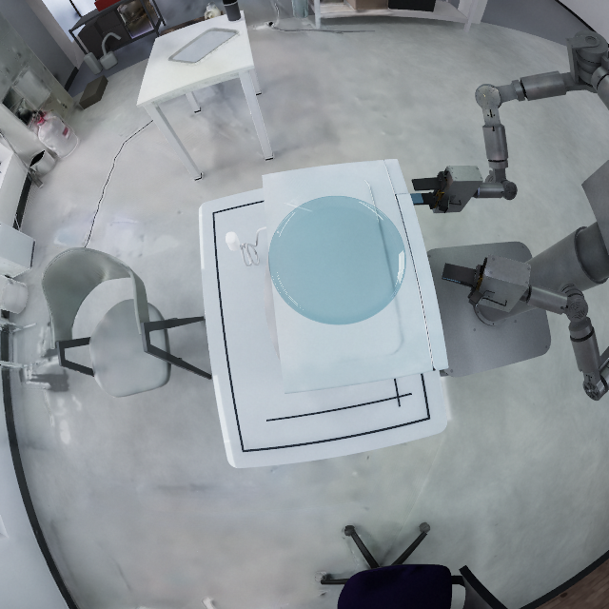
- which farther the grey chair seen at x=129, y=365 vs the glass turntable seen at x=348, y=275: grey chair
- pixel x=163, y=498 distance from lens (meters): 1.42
- the tray seen at x=194, y=46 / the grey chair seen at x=129, y=365 distance (meters): 1.71
